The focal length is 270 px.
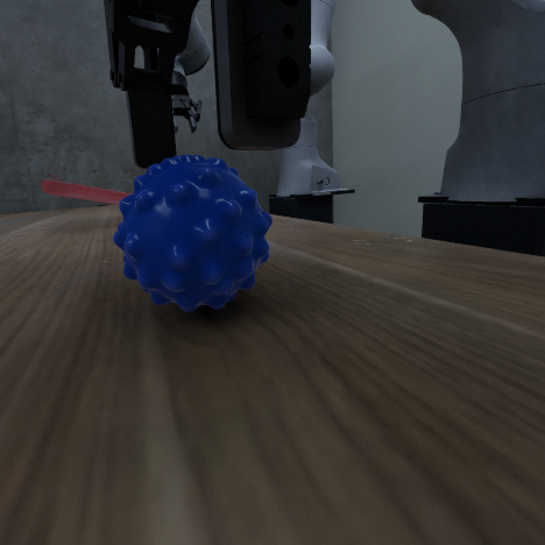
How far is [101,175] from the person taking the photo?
3.034 ft

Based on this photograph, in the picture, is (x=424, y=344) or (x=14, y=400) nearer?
(x=14, y=400)

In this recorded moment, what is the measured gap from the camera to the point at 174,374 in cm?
7.6

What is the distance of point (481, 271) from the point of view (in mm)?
154

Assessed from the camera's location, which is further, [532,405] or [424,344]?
[424,344]

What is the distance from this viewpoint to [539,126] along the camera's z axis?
1.219 ft

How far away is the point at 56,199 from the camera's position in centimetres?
87.0

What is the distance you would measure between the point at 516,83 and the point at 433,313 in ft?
1.41

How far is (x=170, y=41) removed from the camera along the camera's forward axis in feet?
0.34

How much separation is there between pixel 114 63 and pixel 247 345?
0.15 m

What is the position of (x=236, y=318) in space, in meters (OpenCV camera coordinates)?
(-0.018, 0.014, 0.105)

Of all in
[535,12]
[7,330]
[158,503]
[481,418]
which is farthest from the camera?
[535,12]

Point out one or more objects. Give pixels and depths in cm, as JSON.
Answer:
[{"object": "blue spiky ball", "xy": [199, 246], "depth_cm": 7.9}]

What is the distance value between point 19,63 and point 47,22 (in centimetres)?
18.2

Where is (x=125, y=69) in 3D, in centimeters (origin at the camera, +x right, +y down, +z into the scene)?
(-7.3, -9.9, 10.1)

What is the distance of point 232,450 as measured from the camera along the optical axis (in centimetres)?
5.8

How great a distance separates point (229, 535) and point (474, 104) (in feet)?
1.73

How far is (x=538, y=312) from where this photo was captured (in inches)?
4.49
